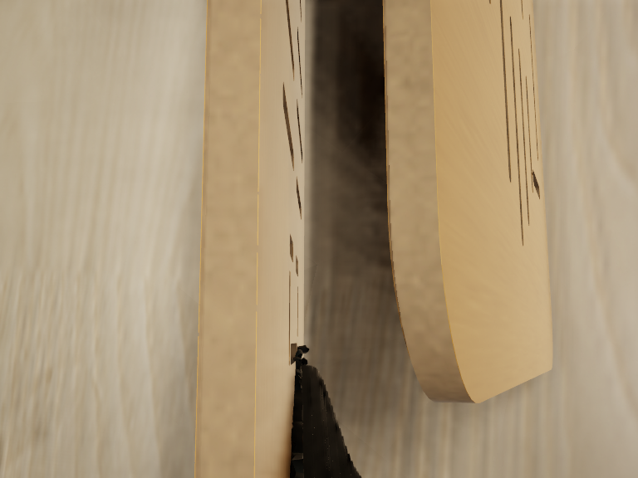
<question>Does the orange brown wooden slotted board seen at column 264, row 45 fall at a range of less than 40 millimeters from the camera? (yes/no)</question>
<answer>no</answer>
<question>Does the point at column 449, row 186 fall at a range of less than 100 millimeters from the camera? (yes/no)</question>
<answer>yes</answer>
<question>Does the point at column 574, row 70 fall at a range of less than 400 millimeters from the camera? (yes/no)</question>
<answer>yes</answer>
